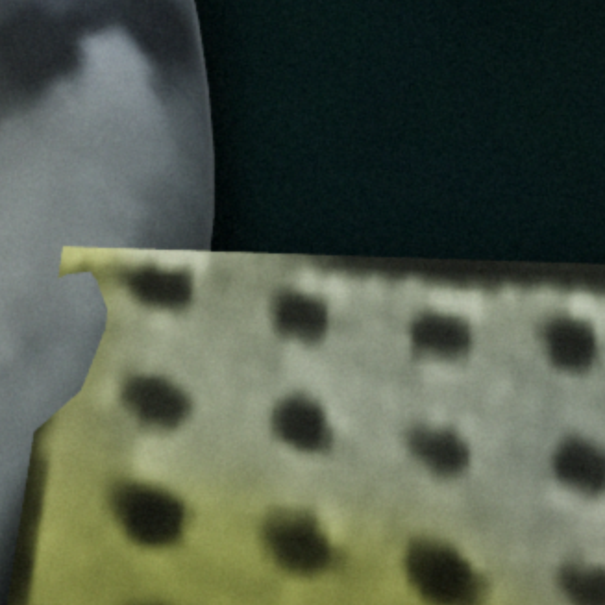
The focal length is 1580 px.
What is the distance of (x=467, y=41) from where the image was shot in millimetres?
271

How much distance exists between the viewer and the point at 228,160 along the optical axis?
256 millimetres

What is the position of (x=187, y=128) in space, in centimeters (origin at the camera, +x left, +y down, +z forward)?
(1.7, -2.6, 24.0)

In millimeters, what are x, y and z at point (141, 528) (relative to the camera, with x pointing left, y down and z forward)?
(19, 27, 193)

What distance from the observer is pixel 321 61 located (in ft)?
0.879

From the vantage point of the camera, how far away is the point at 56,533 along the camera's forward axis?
191 mm

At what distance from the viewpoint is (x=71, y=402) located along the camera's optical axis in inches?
7.79

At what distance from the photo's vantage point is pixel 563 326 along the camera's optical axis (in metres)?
0.216

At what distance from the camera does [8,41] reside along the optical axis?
0.766ft

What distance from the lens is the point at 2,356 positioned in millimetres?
198

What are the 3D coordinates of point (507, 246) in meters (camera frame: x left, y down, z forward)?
(-0.032, -0.009, 0.247)

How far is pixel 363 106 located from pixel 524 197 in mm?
32

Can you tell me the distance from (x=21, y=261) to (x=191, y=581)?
0.155ft

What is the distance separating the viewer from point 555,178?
255 mm
